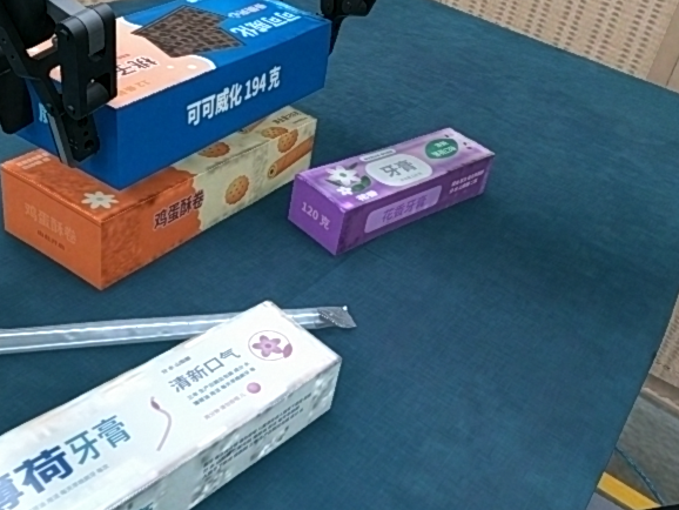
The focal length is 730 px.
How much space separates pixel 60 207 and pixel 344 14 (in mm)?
250

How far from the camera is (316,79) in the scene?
560mm

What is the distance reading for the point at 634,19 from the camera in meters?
1.304

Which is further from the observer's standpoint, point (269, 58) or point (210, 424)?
point (269, 58)

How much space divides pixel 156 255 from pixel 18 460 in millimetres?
200

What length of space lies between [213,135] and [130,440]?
214mm

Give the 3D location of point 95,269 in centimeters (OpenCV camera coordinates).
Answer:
(-15.0, 0.8, 46.6)

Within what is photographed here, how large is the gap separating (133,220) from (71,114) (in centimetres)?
10.7

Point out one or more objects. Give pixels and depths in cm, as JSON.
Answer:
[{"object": "white toothpaste box", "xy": [76, 471], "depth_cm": 32.5}, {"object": "purple box", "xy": [374, 180], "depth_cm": 56.1}]

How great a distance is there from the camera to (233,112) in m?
0.489

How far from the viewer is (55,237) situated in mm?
476

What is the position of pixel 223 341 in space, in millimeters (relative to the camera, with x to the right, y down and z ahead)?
(-61, 45, 399)

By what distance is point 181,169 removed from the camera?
504mm

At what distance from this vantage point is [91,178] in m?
0.480

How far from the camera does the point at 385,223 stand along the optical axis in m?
0.569

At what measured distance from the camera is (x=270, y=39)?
0.500 metres
